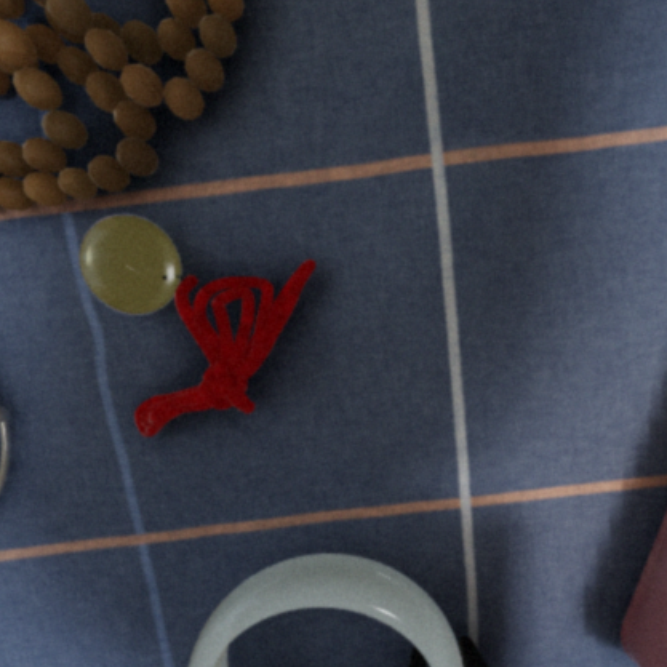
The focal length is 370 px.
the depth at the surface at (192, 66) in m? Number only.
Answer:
0.091
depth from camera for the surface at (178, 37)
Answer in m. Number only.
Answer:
0.092
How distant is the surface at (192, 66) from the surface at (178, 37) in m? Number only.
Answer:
0.007
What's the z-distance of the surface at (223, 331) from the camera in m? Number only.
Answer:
0.093
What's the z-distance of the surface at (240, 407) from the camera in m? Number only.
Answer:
0.095
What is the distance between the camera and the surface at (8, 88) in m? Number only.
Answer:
0.106
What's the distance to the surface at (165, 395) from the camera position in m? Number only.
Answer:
0.107
